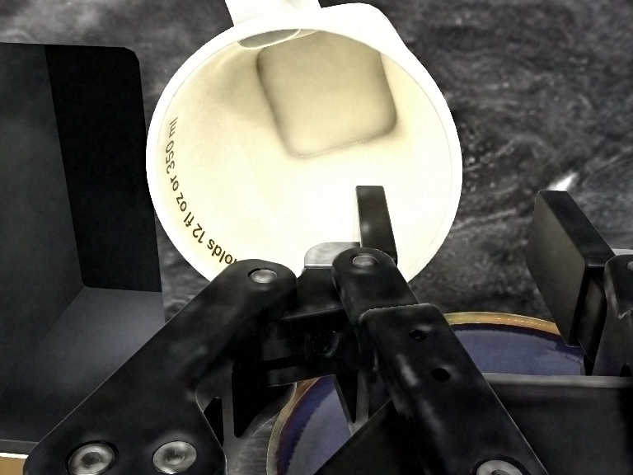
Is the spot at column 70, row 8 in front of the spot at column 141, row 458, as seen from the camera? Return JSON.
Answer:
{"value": false}
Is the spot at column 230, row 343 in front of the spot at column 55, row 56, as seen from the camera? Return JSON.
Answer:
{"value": true}
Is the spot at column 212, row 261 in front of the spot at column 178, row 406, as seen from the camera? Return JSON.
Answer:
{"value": false}
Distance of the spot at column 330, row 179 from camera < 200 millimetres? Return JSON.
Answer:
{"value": false}
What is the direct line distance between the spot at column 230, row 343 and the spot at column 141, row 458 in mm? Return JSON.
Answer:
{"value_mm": 26}
